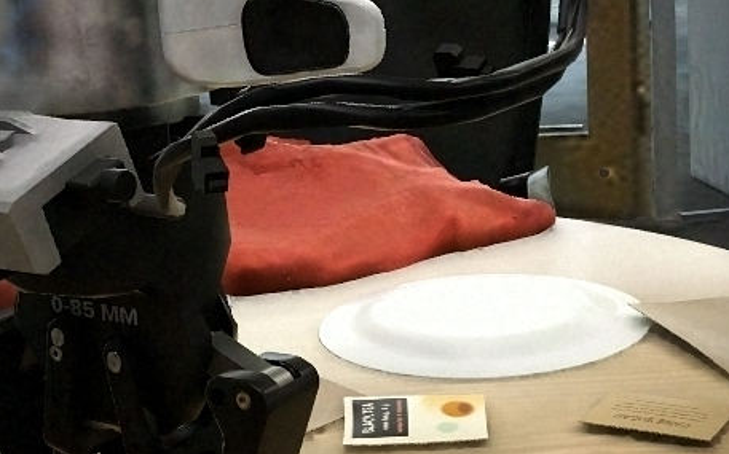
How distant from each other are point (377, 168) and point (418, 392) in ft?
1.072

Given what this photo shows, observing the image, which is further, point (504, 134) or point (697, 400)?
point (504, 134)

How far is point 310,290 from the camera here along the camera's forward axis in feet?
2.858

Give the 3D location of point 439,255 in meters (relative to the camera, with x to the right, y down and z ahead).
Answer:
(0.052, 0.020, 0.929)

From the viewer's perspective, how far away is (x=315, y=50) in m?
0.389

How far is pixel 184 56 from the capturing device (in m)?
0.374

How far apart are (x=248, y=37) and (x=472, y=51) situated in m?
1.309

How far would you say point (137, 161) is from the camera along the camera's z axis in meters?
0.384

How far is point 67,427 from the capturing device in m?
0.430

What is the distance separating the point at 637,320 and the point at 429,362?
129 mm

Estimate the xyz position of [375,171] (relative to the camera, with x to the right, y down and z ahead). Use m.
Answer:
(0.008, -0.041, 0.976)

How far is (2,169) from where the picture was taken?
0.308 m

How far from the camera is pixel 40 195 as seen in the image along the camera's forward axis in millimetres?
299

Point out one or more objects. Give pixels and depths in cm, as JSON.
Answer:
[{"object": "white plate", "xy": [490, 328], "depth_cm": 73.5}, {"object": "small tan packet", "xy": [699, 427], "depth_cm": 60.0}]

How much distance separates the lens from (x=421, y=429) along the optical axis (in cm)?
62.1

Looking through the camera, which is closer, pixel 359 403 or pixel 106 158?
pixel 106 158

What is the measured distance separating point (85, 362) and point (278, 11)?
13.0 cm

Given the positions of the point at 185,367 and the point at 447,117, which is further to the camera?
the point at 185,367
